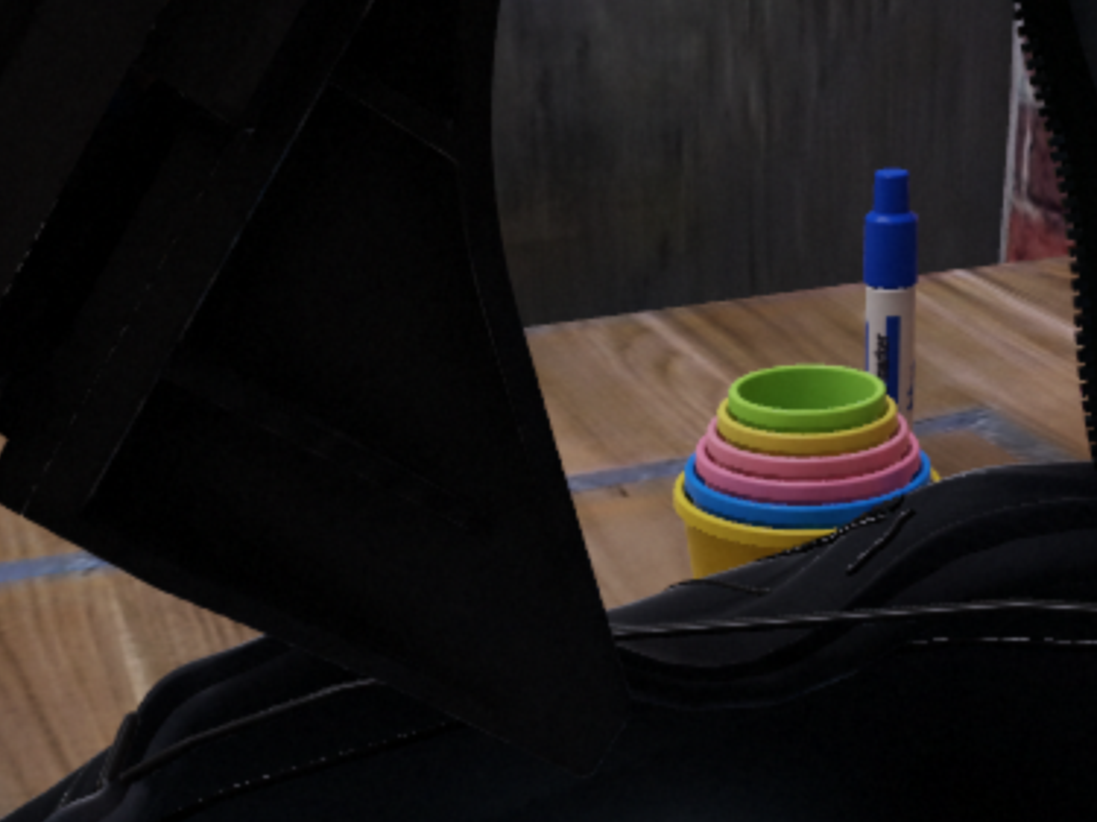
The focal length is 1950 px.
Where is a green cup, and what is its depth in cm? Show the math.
Pixel: (764, 390)
Endpoints: (728, 400), (885, 400)
Span in the image = 885 - 728 = 157 px
Physical span ≈ 4.9 cm
Depth = focal length * physical span / span in the image = 1950 * 4.9 / 157 = 60.9 cm
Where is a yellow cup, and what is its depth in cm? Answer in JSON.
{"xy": [726, 425], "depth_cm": 60.7}
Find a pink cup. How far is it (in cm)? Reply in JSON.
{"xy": [747, 489], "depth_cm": 59.7}
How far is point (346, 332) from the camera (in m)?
0.239
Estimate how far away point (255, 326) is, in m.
0.236
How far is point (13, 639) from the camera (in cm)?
64.3
